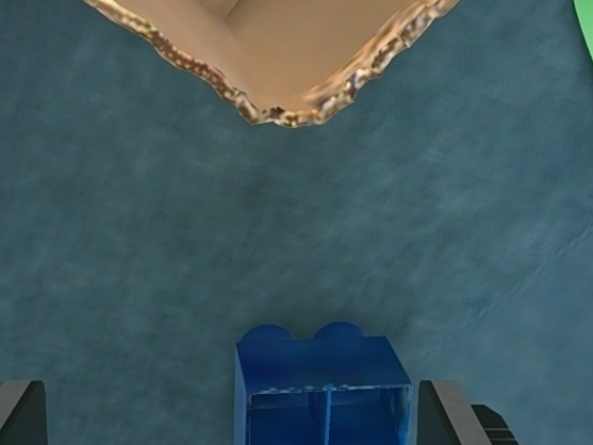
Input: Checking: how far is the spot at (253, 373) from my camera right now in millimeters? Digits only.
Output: 356
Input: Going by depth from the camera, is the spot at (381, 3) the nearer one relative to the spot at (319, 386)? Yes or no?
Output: Yes.
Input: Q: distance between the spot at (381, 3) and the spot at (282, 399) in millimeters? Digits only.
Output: 212
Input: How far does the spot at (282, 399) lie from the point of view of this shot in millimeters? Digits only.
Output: 391
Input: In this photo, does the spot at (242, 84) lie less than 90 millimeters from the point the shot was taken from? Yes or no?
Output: No.
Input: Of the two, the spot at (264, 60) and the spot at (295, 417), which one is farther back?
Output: spot at (295, 417)
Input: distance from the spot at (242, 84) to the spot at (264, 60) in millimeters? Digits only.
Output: 41
